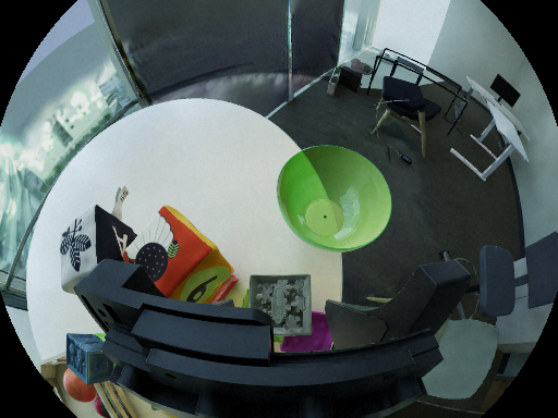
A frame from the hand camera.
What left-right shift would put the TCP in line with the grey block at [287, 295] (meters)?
0.006 m to the right

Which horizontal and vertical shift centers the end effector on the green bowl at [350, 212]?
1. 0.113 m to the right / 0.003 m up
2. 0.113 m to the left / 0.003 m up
1. 0.113 m to the right / 0.003 m up

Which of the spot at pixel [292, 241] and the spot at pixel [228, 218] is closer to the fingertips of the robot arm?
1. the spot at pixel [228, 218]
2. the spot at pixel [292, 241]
2. the spot at pixel [292, 241]

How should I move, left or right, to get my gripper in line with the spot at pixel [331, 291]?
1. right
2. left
1. right

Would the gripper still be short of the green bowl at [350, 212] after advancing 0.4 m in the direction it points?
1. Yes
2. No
2. No

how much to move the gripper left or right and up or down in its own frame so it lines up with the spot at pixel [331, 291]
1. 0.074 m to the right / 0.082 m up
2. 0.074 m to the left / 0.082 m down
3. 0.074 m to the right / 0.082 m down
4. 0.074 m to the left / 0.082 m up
3. 0.074 m to the right / 0.082 m down

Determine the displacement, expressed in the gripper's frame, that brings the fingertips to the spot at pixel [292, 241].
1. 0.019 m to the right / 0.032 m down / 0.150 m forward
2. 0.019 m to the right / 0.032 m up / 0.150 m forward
1. 0.019 m to the right / 0.032 m down / 0.150 m forward

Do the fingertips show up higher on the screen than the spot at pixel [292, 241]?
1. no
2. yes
1. no

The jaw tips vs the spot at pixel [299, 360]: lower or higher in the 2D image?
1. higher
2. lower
1. higher

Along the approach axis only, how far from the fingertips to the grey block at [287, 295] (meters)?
0.015 m

